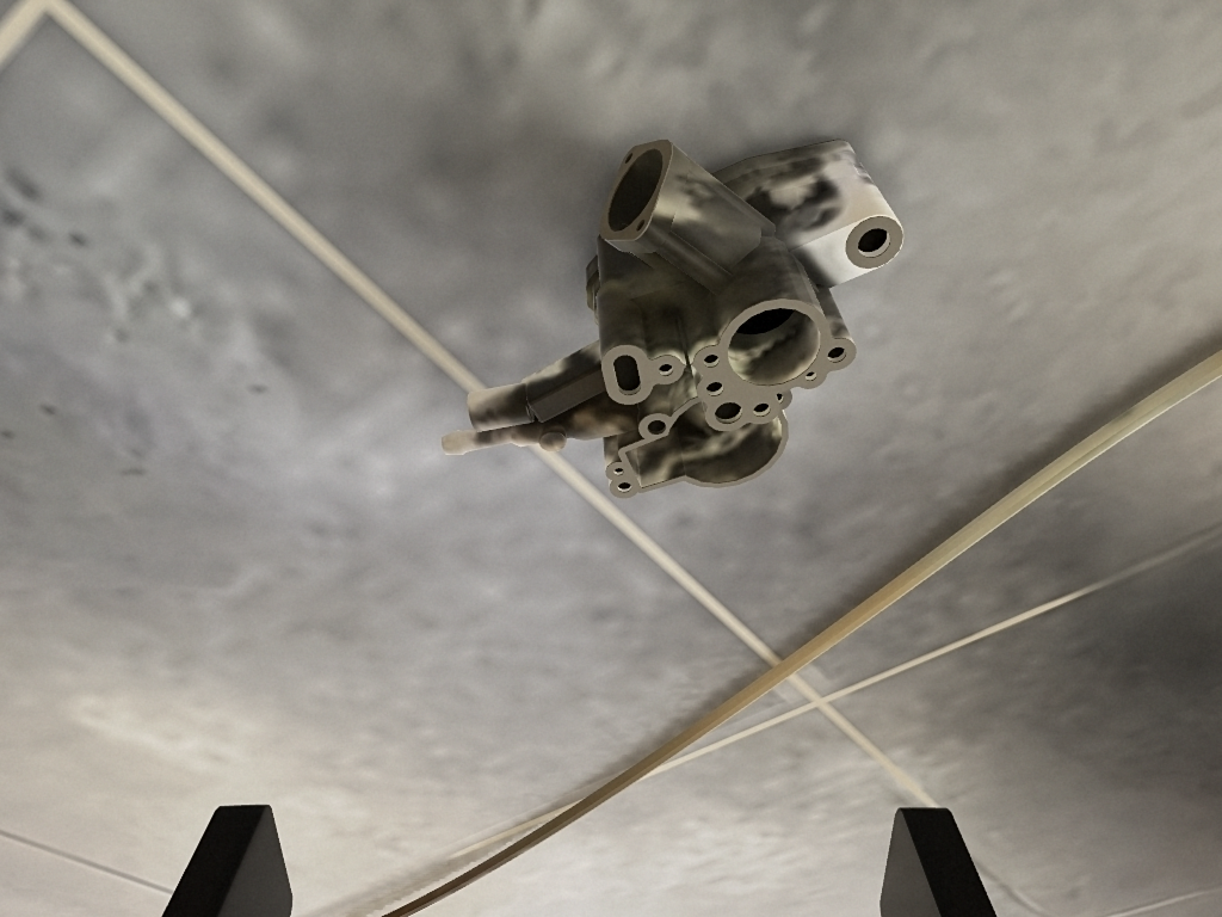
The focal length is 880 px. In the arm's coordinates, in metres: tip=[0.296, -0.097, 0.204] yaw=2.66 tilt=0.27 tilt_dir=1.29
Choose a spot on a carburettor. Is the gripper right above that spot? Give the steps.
Carburettor: at (692, 321)
Where the gripper would land: (567, 230)
Error right in the image ≈ 0.032 m
Error up in the image ≈ 0.001 m
Image right, in the arm's axes = (cos(yaw), sin(yaw)) = (cos(2.66), sin(2.66)) = (-0.886, 0.463)
Image up, in the arm's axes = (-sin(yaw), cos(yaw)) = (-0.463, -0.886)
Move = error right · image right + error up · image up = 0.032 · (-0.886, 0.463) + 0.001 · (-0.463, -0.886) = (-0.029, 0.014) m
Goal = tip + move = (0.296, -0.097) + (-0.029, 0.014) = (0.267, -0.083) m
Distance to move = √((-0.029)² + 0.014²) = 0.032 m
Lined up (within 0.02 m)? 0.032 ≥ 0.02, so no
